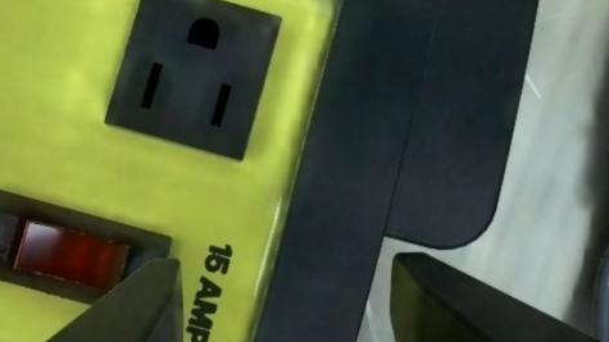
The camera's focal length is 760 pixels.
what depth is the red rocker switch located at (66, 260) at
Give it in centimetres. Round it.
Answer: It's 13 cm away.
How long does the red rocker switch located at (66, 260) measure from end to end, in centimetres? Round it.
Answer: Around 2 cm long.
